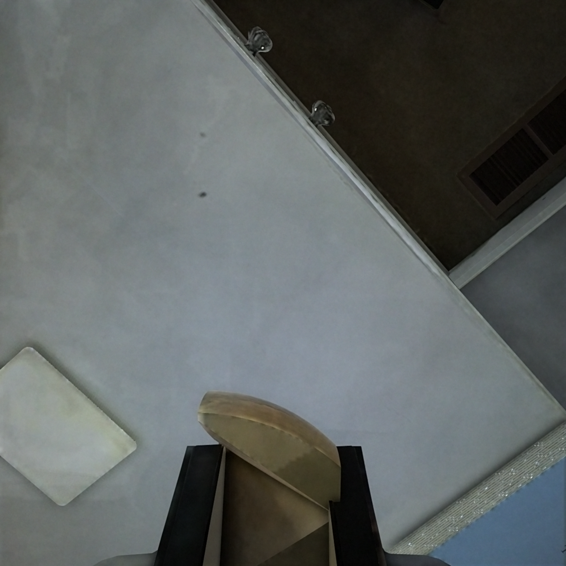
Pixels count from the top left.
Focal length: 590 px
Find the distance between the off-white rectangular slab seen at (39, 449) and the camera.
Maybe 20.6 cm.

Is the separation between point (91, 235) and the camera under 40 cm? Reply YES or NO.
YES

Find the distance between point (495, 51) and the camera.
About 116.0 cm from the camera.

